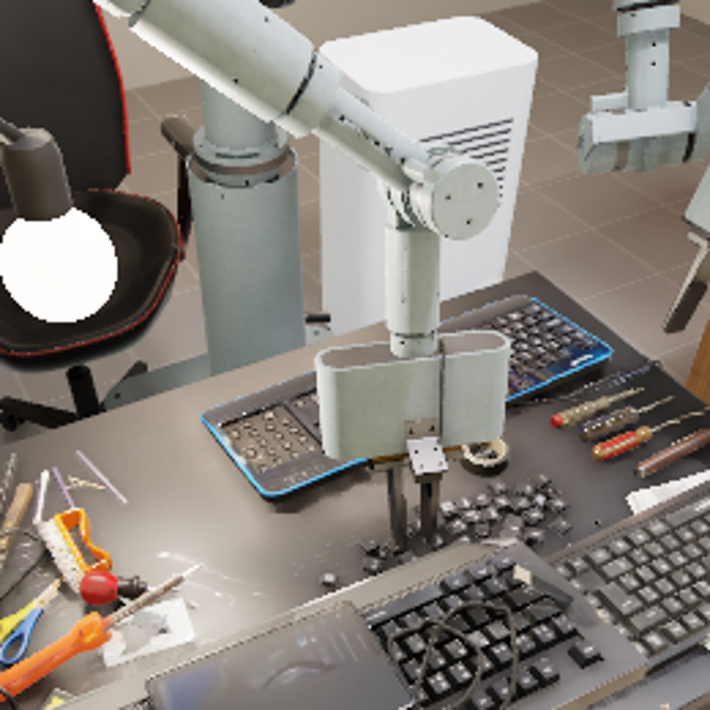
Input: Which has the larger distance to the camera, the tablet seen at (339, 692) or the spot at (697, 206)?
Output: the spot at (697, 206)
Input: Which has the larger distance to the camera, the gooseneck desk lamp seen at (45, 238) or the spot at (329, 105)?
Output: the gooseneck desk lamp seen at (45, 238)
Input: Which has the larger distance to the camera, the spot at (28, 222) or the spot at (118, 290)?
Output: the spot at (118, 290)
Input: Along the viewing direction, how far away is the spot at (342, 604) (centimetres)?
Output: about 66 centimeters
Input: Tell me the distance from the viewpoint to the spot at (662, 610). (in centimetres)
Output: about 75 centimeters
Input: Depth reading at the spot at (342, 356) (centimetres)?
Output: about 73 centimeters
